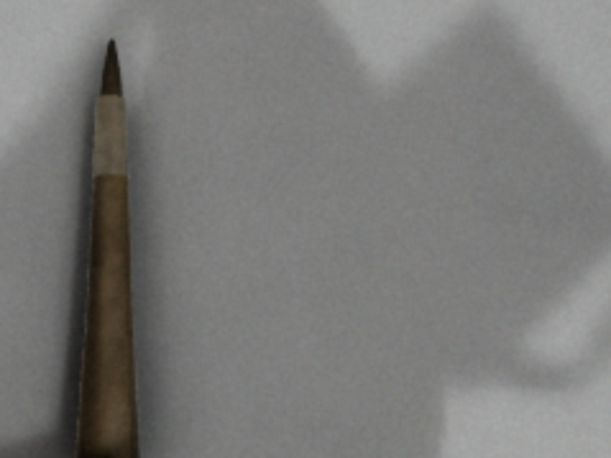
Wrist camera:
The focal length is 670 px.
In the real scene, the brown handled chisel @ (113, 328) and the spot at pixel (113, 367) are separated by 0.8 cm, point to point.
In the real scene, the spot at pixel (548, 344) and the spot at pixel (402, 262) are separated by 4.2 cm, point to point.
In the real scene, the spot at pixel (44, 275) and the spot at pixel (123, 221) are separated by 2.4 cm, point to point.
In the real scene, the spot at pixel (556, 392) and the spot at pixel (558, 157) are separated by 6.0 cm, point to point.
Measured from the camera, the brown handled chisel @ (113, 328) is 14.7 cm away.
Measured from the camera, the spot at pixel (123, 221) is 15.4 cm away.
